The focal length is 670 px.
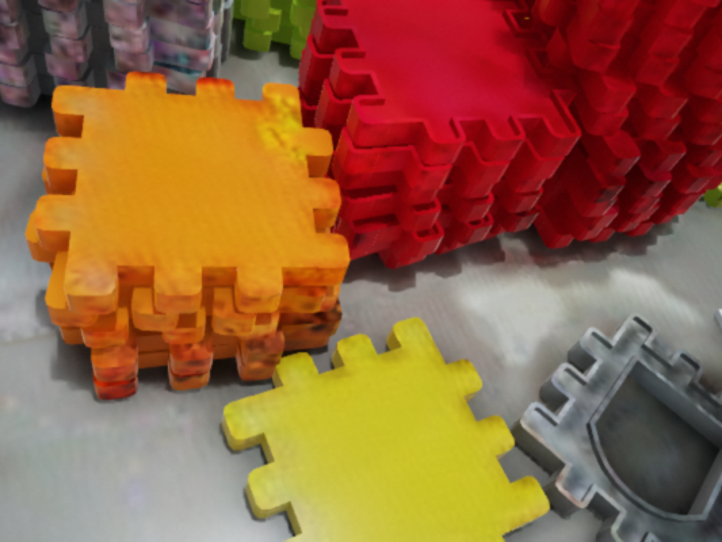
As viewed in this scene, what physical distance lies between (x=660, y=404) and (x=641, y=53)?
0.269ft

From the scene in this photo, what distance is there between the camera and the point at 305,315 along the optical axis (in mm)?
138

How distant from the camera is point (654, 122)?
151 millimetres

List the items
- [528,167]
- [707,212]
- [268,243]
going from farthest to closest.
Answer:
[707,212] → [528,167] → [268,243]

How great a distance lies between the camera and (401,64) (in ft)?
0.468

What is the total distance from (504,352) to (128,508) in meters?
0.088

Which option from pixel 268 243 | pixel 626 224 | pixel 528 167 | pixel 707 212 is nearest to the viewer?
pixel 268 243

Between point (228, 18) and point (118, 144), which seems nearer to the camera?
point (118, 144)

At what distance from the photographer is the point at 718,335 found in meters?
0.178

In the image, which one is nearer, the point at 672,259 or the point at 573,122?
the point at 573,122

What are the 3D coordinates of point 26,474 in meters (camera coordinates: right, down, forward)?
(-0.060, 0.037, 0.122)

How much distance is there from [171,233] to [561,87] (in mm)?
92

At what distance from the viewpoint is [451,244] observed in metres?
0.163

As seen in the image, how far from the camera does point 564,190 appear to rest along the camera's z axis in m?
0.175

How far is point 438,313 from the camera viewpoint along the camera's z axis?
0.530 ft

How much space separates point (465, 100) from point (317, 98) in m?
0.037

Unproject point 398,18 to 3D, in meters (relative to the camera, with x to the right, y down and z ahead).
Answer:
(0.009, -0.057, 0.152)

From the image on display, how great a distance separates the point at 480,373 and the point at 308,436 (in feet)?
0.150

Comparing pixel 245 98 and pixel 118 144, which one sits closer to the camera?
pixel 118 144

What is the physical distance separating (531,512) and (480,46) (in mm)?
101

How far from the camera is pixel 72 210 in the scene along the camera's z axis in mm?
117

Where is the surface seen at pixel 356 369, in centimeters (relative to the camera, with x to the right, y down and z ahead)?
(-0.1, 2.1, 14.1)

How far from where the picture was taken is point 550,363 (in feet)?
0.528
